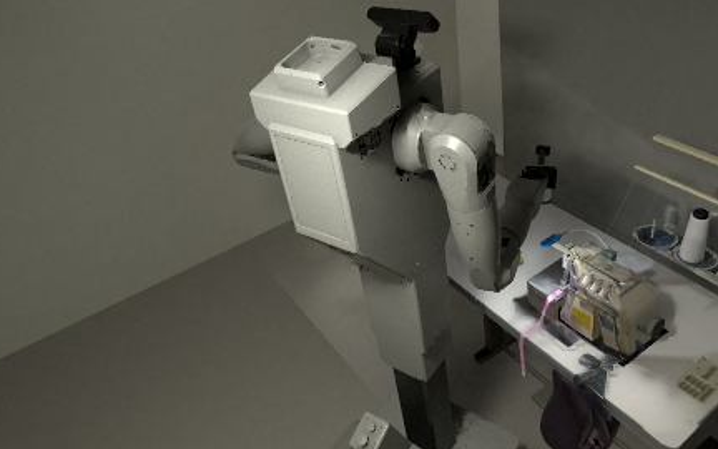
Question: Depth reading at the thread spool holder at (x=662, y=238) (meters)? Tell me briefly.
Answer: 1.98 m.

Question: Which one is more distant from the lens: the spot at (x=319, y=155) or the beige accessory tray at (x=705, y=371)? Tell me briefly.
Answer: Looks like the beige accessory tray at (x=705, y=371).

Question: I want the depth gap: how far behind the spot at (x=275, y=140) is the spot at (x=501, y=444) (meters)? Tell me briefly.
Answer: Roughly 0.82 m.

